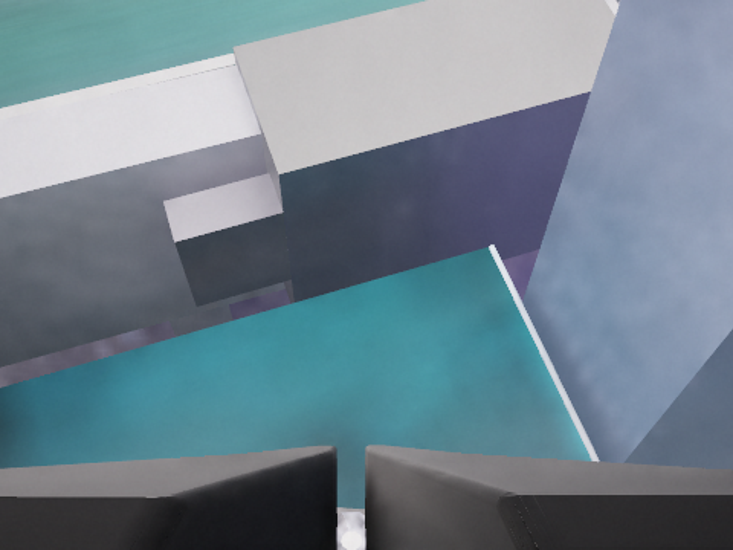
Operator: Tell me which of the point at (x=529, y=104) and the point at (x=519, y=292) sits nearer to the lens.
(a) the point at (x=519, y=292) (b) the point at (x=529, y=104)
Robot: b
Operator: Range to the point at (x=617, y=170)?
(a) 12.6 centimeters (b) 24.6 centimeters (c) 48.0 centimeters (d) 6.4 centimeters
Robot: a
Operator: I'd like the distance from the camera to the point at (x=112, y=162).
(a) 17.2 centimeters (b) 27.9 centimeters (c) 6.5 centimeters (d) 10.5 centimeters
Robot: a
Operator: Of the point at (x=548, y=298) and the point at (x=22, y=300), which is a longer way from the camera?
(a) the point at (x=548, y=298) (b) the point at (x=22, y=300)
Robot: b
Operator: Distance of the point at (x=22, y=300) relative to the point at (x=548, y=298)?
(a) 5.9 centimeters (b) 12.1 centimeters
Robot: b
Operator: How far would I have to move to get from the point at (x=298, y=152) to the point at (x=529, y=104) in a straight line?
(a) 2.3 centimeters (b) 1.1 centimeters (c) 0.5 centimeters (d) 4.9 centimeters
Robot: d
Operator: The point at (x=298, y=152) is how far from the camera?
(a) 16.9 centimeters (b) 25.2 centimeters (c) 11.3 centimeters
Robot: a
